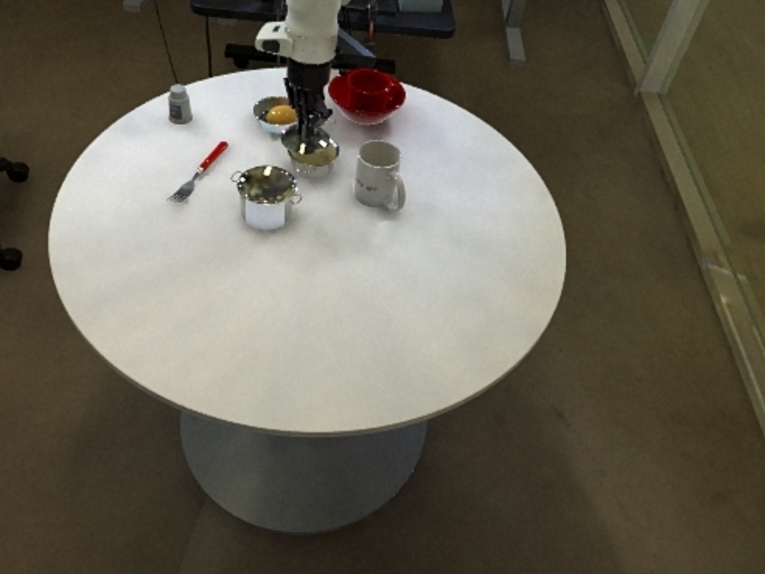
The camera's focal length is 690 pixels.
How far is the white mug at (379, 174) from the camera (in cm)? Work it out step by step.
Actual span ≈ 12.2 cm
Edge pixels: (379, 140), (379, 206)
Span in pixels = 206 − 140 = 66 px
Distance = focal length × actual span / span in pixels = 690 × 12.2 / 66 = 127.5 cm
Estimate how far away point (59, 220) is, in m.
1.14
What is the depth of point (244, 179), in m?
1.18
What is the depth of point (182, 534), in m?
1.48
